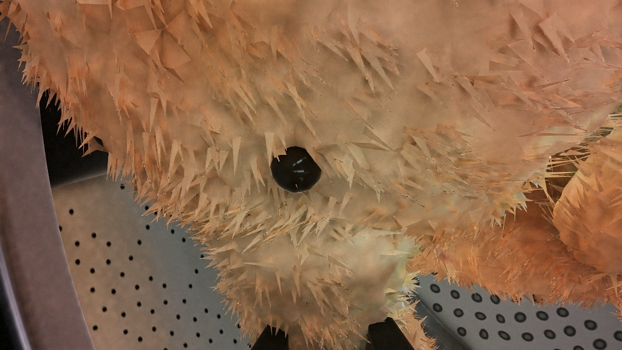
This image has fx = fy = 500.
Check which of the spot at pixel <147, 102> and the spot at pixel <569, 276> is farther from the camera. Use a full sentence. Answer: When the spot at pixel <147, 102> and the spot at pixel <569, 276> are compared by camera distance, the farther is the spot at pixel <569, 276>.
Not the pixel distance, the real one: how far is the spot at pixel <569, 276> from the spot at pixel <30, 295> in millimeters? Use a full sentence. Answer: The spot at pixel <569, 276> and the spot at pixel <30, 295> sit about 150 millimetres from each other.
Which of the spot at pixel <334, 307> or the spot at pixel <619, 331> is the shorter distance from the camera? Use a full sentence. Answer: In this photo, of the spot at pixel <334, 307> and the spot at pixel <619, 331>, the one closer to the camera is the spot at pixel <334, 307>.
Depth estimate for the spot at pixel <118, 270>, please. (Unit: millimeters) Use a full sentence. Answer: The image puts the spot at pixel <118, 270> at a depth of 281 millimetres.
